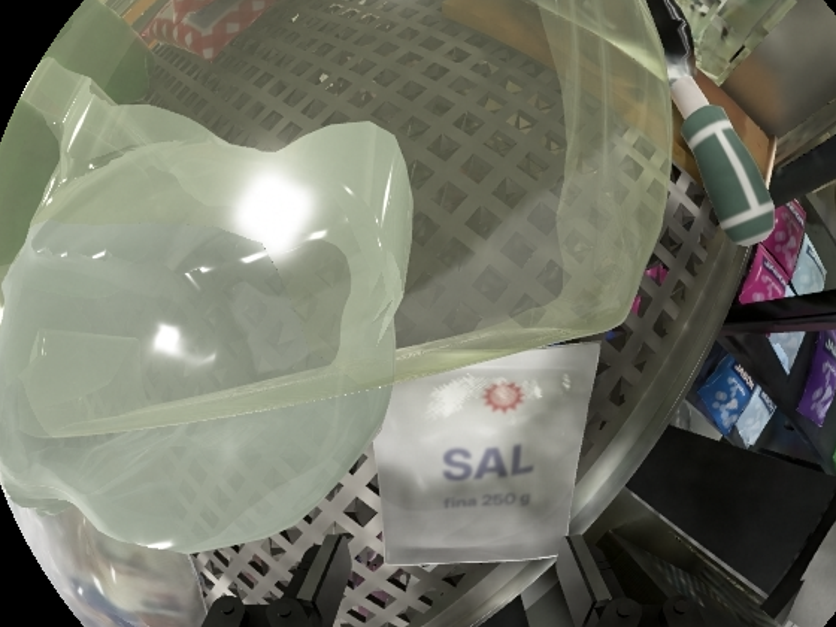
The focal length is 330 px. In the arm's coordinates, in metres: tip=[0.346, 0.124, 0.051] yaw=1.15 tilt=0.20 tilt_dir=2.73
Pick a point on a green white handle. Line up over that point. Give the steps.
Green white handle: at (711, 126)
Where the gripper would land: (454, 541)
Offset right in the picture ≈ 0.134 m
Offset up in the picture ≈ 0.191 m
Picture right, in the arm's axes = (cos(yaw), sin(yaw)) = (cos(1.15), sin(1.15)) = (0.408, 0.913)
Picture up, in the arm's axes = (-sin(yaw), cos(yaw)) = (-0.913, 0.408)
Move = offset right * picture right + offset up * picture up = 0.134 * (0.408, 0.913) + 0.191 * (-0.913, 0.408) = (-0.120, 0.200) m
Goal = tip + move = (0.346, 0.124) + (-0.120, 0.200) = (0.226, 0.324) m
Distance to move = sqrt((-0.120)^2 + 0.200^2) = 0.233 m
Lined up already (within 0.02 m)? 0.233 >= 0.02, so no
